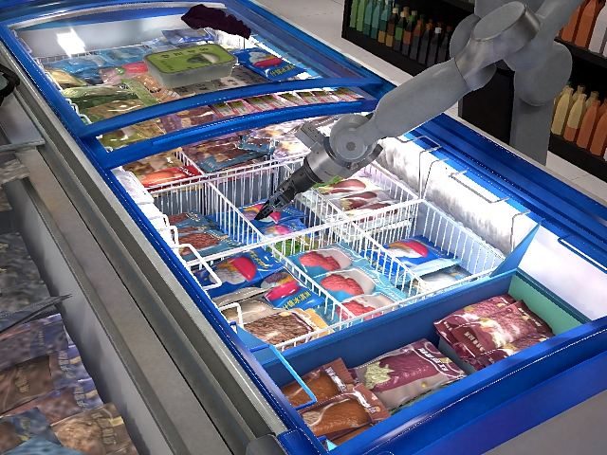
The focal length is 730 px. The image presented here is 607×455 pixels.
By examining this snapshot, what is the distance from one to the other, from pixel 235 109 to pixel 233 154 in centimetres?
15.5

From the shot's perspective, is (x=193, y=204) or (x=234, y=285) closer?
(x=234, y=285)

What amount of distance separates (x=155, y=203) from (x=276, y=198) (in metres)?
0.270

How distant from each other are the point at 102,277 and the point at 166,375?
221mm

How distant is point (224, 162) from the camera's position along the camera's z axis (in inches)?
64.16

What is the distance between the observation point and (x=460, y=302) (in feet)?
4.429

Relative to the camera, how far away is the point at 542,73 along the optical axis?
5.156 feet

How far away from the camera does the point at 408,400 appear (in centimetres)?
120.4

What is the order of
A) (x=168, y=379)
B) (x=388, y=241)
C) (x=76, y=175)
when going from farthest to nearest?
(x=388, y=241) > (x=76, y=175) > (x=168, y=379)

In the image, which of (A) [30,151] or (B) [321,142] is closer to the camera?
(A) [30,151]

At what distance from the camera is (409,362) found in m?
1.266

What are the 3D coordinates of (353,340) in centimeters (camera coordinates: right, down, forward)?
(8.4, 19.2, 123.2)

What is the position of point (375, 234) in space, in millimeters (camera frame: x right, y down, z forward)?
(157, 16, 1589)

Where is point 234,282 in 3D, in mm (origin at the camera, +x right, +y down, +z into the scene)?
(-123, 97, 1296)

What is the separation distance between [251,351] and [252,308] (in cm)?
25.7

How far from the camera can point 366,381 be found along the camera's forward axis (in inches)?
48.24

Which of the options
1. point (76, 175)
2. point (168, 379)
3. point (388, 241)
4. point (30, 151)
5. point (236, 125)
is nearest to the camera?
point (168, 379)

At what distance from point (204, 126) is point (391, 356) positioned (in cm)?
57.3

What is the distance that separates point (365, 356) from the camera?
127.5 cm

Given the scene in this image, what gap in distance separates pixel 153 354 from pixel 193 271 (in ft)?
1.649

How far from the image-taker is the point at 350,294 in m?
1.349

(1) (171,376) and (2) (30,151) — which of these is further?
(2) (30,151)

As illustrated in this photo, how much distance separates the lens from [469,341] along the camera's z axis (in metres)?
1.290
